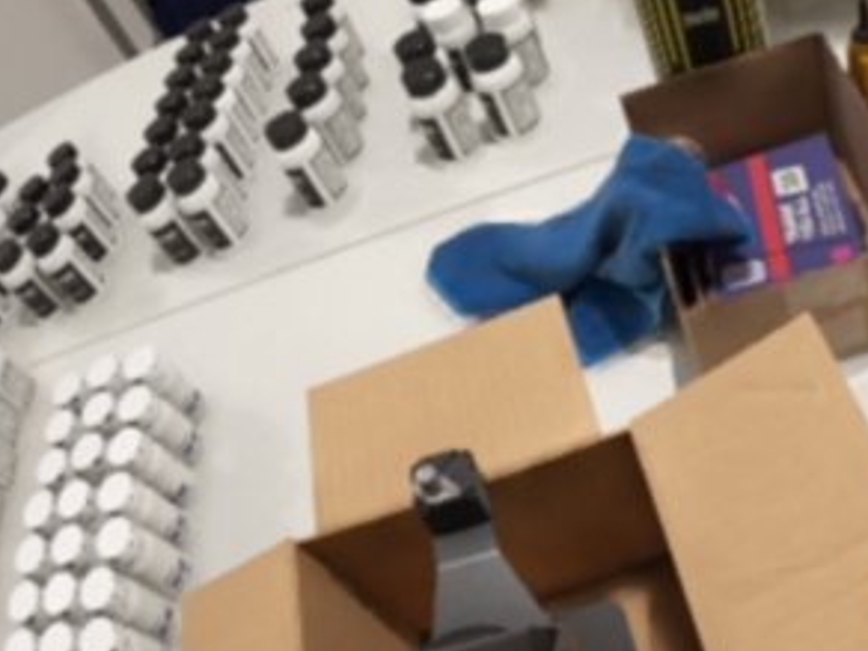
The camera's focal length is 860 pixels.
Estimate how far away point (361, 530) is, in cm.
40.8
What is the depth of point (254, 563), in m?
0.411
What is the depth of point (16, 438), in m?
0.751
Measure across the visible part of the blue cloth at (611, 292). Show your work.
Physical size ≈ 11.5 cm
Opposite edges: (564, 208), (638, 340)
Size in pixels = √((638 - 564)² + (340 - 208)²) = 151 px
